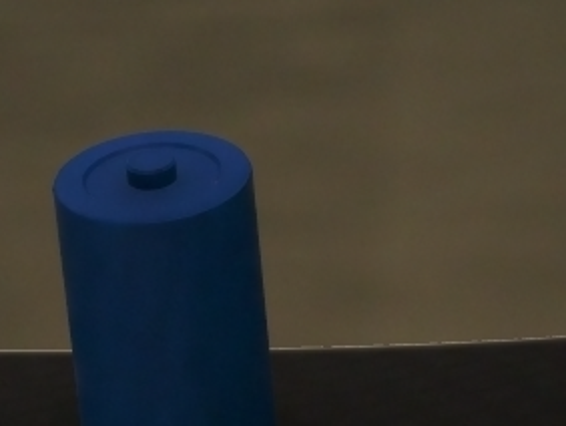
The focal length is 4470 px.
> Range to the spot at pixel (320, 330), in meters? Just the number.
2.3
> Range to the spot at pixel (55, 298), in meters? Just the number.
2.4
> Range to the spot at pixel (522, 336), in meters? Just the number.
2.3
